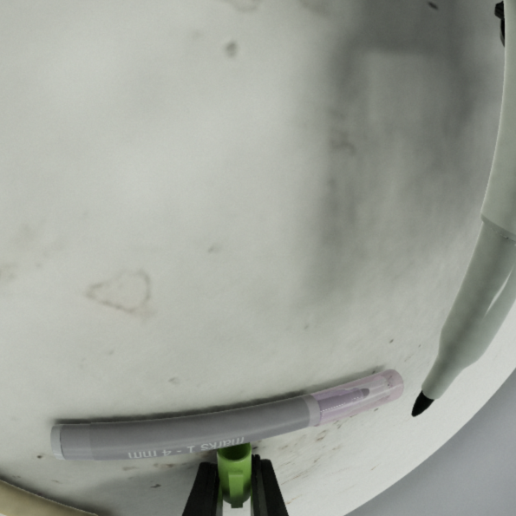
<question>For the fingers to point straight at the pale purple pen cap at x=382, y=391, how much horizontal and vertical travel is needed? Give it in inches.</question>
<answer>Right by 2.1 inches; up by 1.5 inches.</answer>
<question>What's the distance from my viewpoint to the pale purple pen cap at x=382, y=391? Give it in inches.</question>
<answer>About 3.7 inches.</answer>
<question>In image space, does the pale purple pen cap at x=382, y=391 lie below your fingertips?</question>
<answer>No.</answer>
